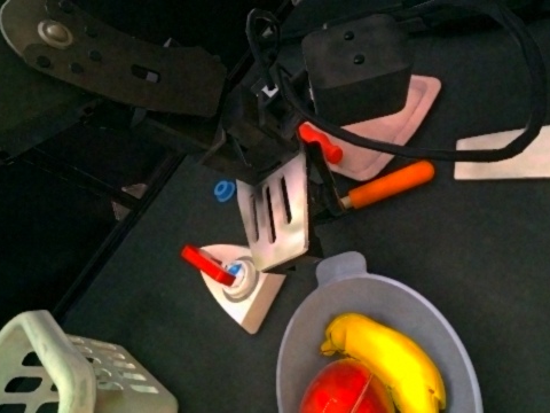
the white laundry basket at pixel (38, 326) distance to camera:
263mm
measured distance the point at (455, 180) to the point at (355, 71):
171mm
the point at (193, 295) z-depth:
334mm
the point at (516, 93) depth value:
218mm
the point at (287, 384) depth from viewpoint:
174mm
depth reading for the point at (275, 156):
161mm
